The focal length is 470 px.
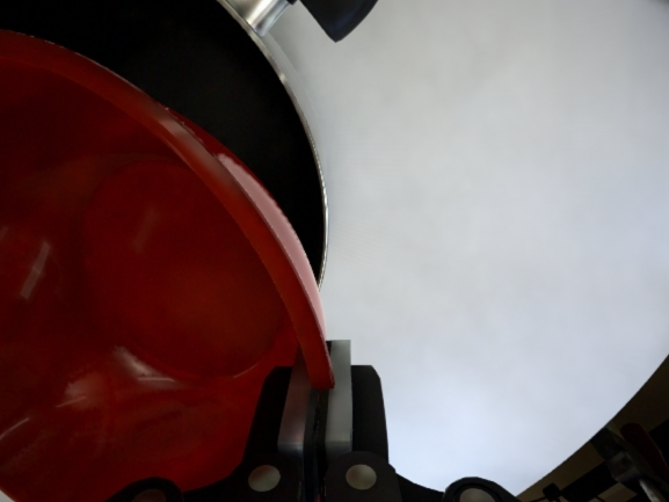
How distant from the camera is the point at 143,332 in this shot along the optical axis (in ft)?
0.627

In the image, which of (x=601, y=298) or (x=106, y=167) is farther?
(x=601, y=298)

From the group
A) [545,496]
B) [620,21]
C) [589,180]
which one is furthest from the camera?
[545,496]

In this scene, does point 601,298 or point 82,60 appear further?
point 601,298

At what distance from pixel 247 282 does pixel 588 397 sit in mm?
341

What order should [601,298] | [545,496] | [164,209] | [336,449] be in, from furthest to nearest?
[545,496] > [601,298] > [164,209] > [336,449]

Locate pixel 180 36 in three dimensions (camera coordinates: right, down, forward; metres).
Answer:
(-0.089, -0.124, 0.274)

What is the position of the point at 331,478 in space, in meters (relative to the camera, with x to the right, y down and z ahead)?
(-0.001, 0.038, 0.079)

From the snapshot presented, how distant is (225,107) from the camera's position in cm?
28.9

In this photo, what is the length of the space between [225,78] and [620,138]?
251mm

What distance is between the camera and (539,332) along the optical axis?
355 mm

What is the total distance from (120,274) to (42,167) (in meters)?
0.046

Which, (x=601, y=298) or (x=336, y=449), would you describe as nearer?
(x=336, y=449)

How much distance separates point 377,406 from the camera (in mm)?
101

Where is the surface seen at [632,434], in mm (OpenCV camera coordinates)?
(311, 191, 482)

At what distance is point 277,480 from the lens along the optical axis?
3.10 inches

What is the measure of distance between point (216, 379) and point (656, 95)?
0.304m

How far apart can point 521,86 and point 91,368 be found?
27.5 centimetres

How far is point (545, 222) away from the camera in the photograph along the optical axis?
1.048 feet

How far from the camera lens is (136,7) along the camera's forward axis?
10.52 inches

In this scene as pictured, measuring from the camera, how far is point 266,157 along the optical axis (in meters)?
0.301

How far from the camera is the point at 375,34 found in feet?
0.897

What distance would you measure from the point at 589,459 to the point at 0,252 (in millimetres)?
1633
